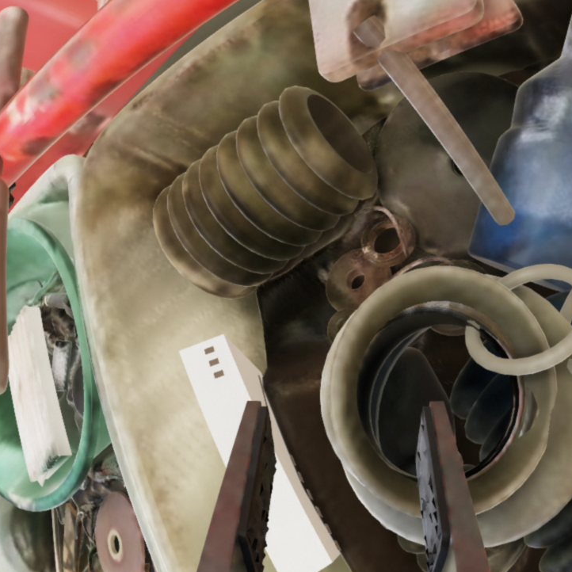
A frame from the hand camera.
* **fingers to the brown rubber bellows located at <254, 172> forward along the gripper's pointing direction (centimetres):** 17.0
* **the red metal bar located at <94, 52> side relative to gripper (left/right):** left
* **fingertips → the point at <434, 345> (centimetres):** 19.8
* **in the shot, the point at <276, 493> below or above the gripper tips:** below
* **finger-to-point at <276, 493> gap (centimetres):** 13.0
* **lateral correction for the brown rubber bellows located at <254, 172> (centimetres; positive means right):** -5.2
